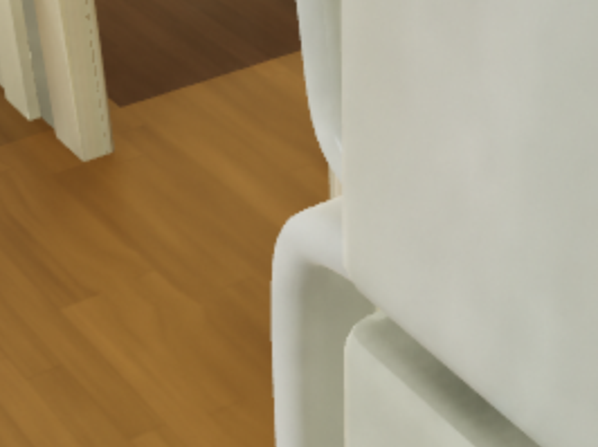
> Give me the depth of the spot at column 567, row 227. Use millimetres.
173 mm
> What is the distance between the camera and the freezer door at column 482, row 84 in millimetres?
179 mm
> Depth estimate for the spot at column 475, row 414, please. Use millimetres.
218 mm
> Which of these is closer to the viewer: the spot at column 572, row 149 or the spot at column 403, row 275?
the spot at column 572, row 149
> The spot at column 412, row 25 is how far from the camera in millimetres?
188 mm
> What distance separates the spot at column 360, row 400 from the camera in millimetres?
239 mm
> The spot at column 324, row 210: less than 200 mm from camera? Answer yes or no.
no
